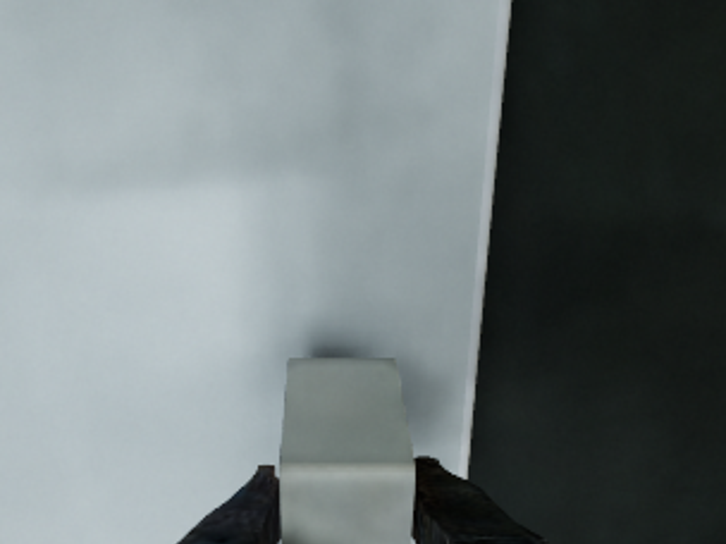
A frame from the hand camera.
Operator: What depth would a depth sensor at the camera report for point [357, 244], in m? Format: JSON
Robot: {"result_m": 0.134}
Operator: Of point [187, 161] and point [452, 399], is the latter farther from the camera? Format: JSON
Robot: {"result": true}
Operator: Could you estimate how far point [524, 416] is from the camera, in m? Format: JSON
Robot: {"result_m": 0.158}
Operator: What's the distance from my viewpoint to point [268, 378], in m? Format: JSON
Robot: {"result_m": 0.144}
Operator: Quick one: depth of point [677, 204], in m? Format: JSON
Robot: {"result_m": 0.141}
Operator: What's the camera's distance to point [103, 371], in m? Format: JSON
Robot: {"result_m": 0.141}
